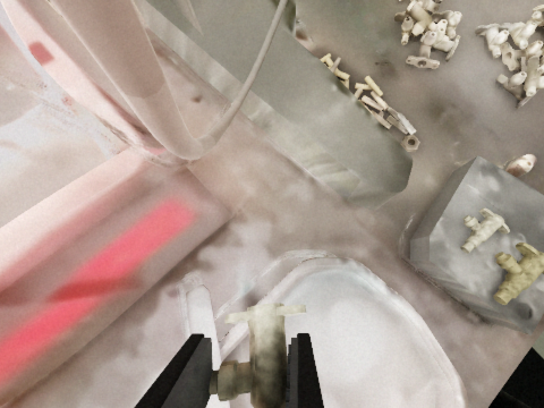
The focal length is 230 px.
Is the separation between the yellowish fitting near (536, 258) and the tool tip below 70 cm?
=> yes
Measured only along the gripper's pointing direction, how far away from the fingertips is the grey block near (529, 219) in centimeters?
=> Close to 16.4 cm.
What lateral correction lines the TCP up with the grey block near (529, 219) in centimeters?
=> About 26.2 cm to the right.
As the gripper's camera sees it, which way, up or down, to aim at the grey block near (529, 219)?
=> Go up to aim at the grey block near (529, 219).
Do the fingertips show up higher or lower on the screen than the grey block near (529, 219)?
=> In the picture, the fingertips appear lower than the grey block near (529, 219).
